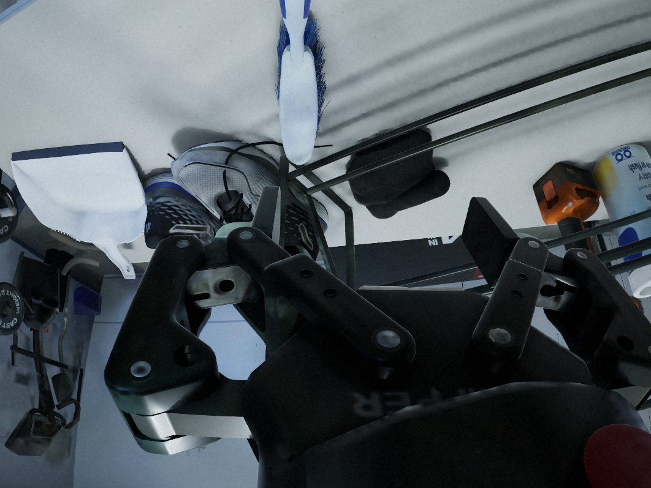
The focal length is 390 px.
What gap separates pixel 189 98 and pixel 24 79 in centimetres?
22.8

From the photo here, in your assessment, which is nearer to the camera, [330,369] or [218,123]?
[330,369]

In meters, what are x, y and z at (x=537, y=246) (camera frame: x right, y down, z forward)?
(0.072, 0.001, 0.120)

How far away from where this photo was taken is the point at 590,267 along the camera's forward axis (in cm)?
11.1

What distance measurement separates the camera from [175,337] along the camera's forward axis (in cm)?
7.9

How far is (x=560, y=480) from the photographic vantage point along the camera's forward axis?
31 millimetres

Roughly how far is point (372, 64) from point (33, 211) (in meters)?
0.61

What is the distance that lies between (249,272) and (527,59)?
0.41m

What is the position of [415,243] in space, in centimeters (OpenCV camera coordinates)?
(35.1, -0.1, 151.6)

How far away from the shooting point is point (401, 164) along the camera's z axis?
503 millimetres

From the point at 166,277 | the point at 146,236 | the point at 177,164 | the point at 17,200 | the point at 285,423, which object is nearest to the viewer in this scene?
the point at 285,423

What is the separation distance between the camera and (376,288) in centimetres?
10.4

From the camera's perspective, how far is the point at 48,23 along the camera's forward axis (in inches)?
11.92

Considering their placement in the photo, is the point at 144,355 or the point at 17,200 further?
the point at 17,200

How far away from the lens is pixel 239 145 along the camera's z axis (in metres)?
0.49

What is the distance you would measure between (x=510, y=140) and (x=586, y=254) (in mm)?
426

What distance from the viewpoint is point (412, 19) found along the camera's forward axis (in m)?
0.33
